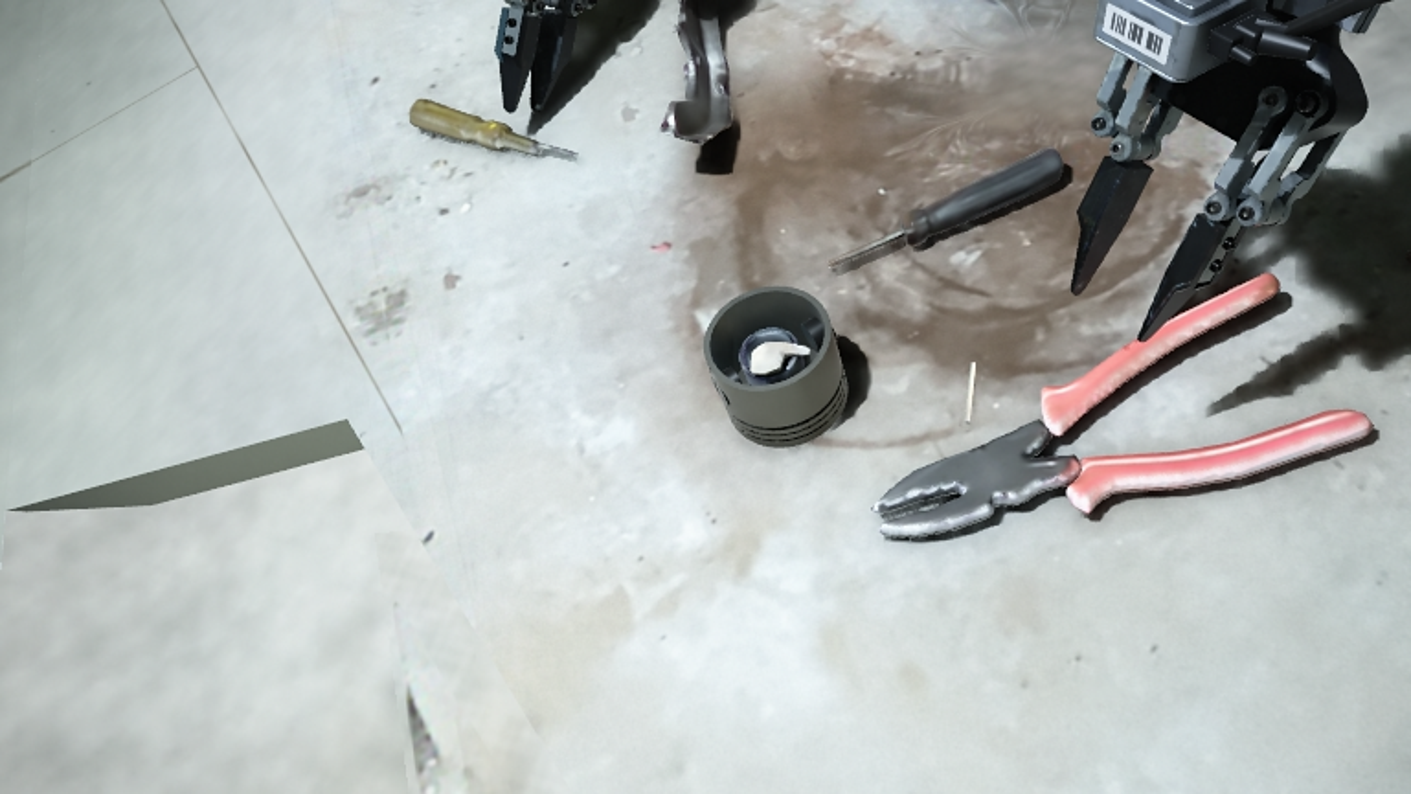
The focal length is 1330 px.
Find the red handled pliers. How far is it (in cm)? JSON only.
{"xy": [989, 486], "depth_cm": 59.3}
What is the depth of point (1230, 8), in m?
0.436
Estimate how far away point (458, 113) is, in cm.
82.8
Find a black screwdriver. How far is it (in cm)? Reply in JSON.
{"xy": [963, 208], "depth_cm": 68.4}
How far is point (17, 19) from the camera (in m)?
1.056
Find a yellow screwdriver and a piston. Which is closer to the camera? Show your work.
Yellow screwdriver: at (441, 122), depth ~ 82.8 cm
Piston: at (825, 383), depth ~ 62.3 cm
Compare the depths: 62.3 < 82.8
Answer: piston
